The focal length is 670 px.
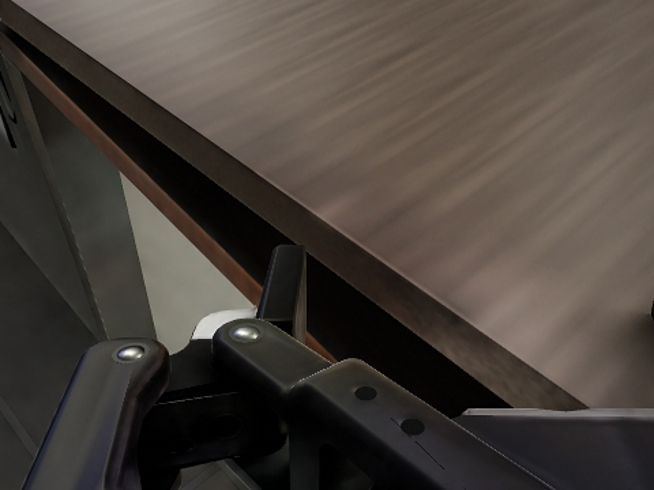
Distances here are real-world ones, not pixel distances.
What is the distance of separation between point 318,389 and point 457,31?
0.21 m

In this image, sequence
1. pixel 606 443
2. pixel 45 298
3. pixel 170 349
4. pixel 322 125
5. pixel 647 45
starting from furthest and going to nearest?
pixel 45 298 → pixel 170 349 → pixel 647 45 → pixel 322 125 → pixel 606 443

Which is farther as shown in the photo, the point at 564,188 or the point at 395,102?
the point at 395,102

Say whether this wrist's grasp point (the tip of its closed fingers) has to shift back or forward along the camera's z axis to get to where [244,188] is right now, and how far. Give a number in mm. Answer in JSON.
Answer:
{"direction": "forward", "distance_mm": 47}

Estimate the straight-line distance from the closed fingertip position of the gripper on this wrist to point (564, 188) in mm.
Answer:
48

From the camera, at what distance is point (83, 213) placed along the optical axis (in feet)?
1.42

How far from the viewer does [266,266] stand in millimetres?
252

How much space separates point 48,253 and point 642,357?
1.675ft

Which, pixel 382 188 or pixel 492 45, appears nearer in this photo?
pixel 382 188

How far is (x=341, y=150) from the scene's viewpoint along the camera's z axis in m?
0.21

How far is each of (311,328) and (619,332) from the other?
109mm

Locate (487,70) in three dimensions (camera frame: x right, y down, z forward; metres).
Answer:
(0.060, -0.065, 0.248)

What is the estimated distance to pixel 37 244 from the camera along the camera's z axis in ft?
1.90

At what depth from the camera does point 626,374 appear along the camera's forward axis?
150 millimetres

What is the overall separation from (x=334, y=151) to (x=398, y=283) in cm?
5.7

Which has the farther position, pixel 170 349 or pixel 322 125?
pixel 170 349

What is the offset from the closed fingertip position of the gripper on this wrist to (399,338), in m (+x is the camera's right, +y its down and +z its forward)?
(-0.011, 0.029, 0.066)

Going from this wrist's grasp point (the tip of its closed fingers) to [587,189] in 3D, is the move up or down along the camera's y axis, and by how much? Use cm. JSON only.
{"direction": "up", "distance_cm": 2.0}

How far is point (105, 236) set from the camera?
46.1 cm

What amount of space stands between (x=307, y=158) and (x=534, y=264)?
3.08 inches

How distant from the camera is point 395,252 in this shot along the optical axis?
18.0cm

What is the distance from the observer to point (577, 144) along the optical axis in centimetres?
21.3

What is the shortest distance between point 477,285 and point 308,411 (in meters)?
0.09

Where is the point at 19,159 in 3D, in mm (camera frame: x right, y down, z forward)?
(-208, -58, 459)

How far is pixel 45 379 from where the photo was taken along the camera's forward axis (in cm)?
57.3

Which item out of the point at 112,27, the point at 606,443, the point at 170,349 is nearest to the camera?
the point at 606,443

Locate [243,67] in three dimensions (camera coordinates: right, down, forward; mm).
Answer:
(-32, -67, 253)
